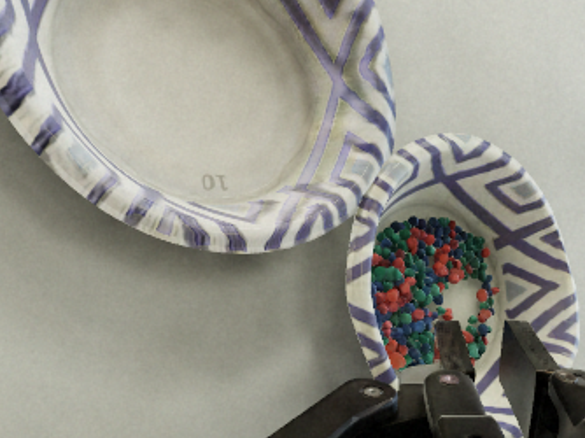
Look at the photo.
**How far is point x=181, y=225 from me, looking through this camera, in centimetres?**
18.2 centimetres

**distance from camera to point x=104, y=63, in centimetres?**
22.0 centimetres

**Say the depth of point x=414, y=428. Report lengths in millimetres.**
109 millimetres

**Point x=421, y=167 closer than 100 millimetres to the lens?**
no

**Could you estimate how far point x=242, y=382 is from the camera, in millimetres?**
212 millimetres

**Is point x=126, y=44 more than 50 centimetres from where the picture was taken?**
no

